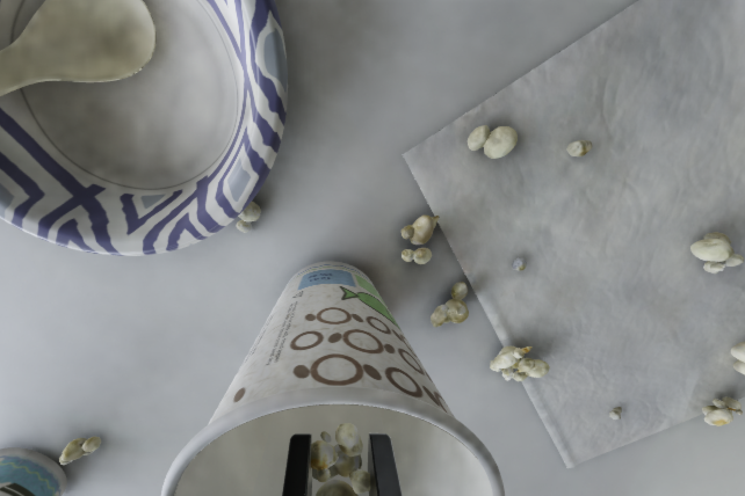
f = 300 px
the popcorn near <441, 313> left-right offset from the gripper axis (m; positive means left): -0.059
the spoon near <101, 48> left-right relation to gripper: left
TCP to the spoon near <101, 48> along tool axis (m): 0.081
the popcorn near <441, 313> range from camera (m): 0.172
